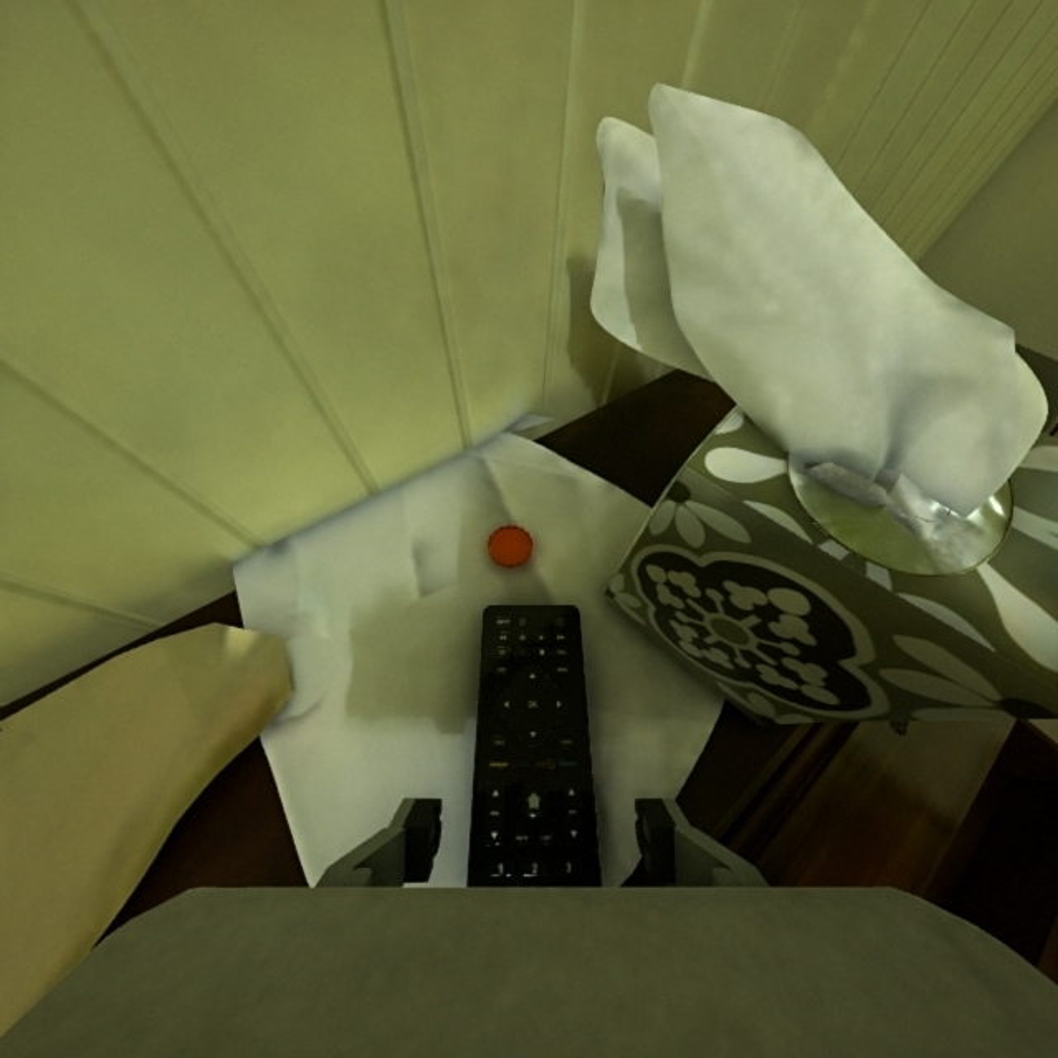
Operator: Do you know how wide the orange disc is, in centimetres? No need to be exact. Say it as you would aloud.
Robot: Three centimetres.
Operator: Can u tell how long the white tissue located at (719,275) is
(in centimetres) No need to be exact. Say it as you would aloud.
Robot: Sixteen centimetres.
